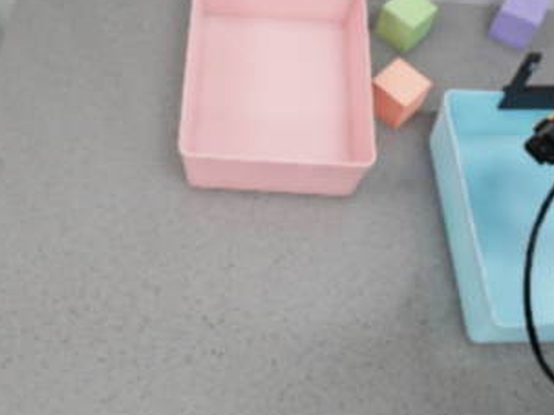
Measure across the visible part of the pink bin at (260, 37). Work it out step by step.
Physical size ≈ 25.5 cm
Edges: (184, 74), (370, 85)
Size in pixels = √((370 - 184)² + (85 - 74)²) = 186 px
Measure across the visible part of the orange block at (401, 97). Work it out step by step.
Physical size ≈ 8.0 cm
Edges: (378, 74), (415, 111)
Size in pixels = √((415 - 378)² + (111 - 74)²) = 52 px
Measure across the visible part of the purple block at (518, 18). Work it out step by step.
Physical size ≈ 6.3 cm
Edges: (499, 9), (537, 28)
Size in pixels = √((537 - 499)² + (28 - 9)²) = 42 px
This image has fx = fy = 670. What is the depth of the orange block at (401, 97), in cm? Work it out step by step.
Distance = focal length · physical size / size in pixels = 670 · 8.0 / 52 = 103.1 cm
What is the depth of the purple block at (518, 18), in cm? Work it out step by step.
Distance = focal length · physical size / size in pixels = 670 · 6.3 / 42 = 100.5 cm
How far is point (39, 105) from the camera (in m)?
0.987
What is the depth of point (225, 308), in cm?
84.9
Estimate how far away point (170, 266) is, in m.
0.873
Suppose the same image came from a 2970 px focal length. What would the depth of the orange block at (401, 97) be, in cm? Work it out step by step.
Distance = focal length · physical size / size in pixels = 2970 · 8.0 / 52 = 456.9 cm
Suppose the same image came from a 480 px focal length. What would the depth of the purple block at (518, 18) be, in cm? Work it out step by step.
Distance = focal length · physical size / size in pixels = 480 · 6.3 / 42 = 72.0 cm
